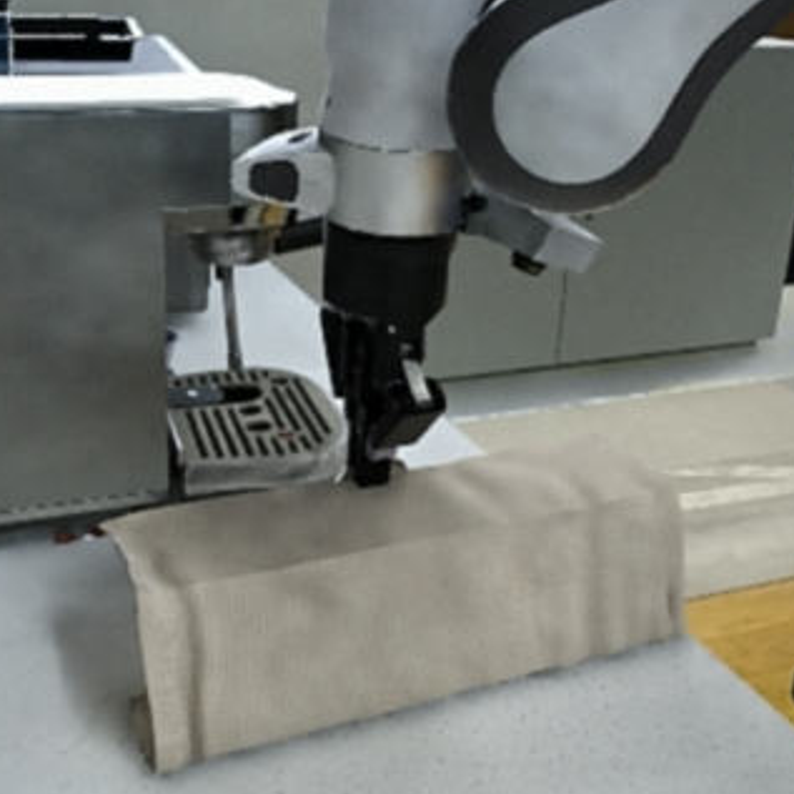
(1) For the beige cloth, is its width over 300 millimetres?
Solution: No.
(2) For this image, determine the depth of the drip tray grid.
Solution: The drip tray grid sits about 878 millimetres away.
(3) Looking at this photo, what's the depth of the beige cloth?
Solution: Around 621 millimetres.
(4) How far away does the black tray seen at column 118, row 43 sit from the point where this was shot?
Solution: Its depth is about 1166 millimetres.
